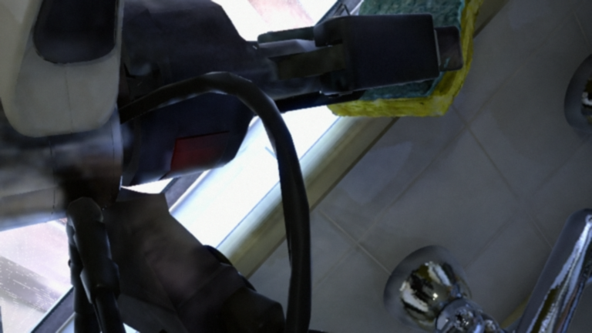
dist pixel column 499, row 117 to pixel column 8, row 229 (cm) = 33.4
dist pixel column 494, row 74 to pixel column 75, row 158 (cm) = 30.5
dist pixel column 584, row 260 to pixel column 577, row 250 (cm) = 0.7
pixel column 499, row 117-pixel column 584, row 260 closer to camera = pixel column 584, row 260
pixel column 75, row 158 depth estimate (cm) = 20.1
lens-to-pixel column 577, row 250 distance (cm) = 36.2
